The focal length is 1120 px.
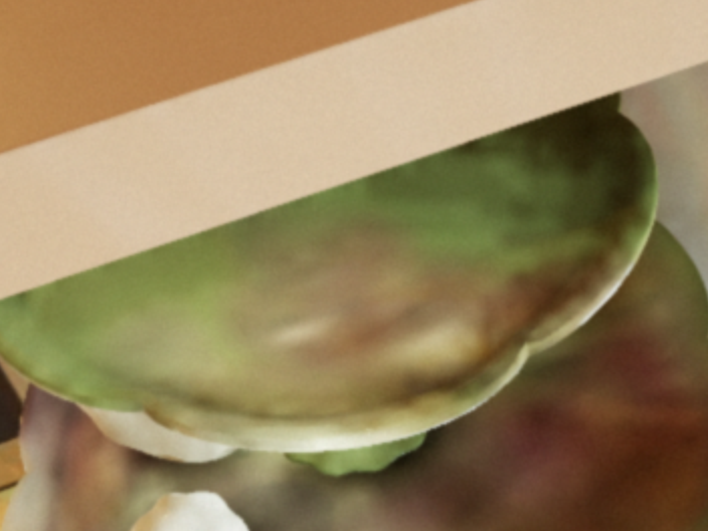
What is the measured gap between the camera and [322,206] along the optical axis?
366 mm

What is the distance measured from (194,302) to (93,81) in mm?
119

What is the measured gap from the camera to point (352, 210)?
36.2 cm

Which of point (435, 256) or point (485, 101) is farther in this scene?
point (435, 256)

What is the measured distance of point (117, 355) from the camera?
0.331m

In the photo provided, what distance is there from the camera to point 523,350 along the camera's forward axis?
1.008 ft

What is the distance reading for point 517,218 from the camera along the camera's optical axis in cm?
34.7

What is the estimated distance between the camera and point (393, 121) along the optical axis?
0.246 meters

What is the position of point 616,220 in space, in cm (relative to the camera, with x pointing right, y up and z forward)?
(7.9, 1.4, 33.5)

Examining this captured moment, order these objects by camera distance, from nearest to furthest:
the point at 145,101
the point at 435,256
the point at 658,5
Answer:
the point at 145,101
the point at 658,5
the point at 435,256

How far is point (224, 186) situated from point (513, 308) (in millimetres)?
114

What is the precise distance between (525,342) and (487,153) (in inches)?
3.37

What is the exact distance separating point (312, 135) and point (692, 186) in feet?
1.243

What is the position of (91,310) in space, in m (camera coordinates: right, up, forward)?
(-0.081, -0.014, 0.346)

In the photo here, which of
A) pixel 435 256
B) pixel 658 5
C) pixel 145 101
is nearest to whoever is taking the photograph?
pixel 145 101

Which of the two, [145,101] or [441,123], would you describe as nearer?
[145,101]

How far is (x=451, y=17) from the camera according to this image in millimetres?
232

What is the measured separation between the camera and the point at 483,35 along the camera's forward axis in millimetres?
238

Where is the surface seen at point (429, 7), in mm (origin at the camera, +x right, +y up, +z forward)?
(16, 54, 233)

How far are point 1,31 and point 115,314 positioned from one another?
110mm

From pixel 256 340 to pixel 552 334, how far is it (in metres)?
0.086

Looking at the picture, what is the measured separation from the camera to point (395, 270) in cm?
34.2
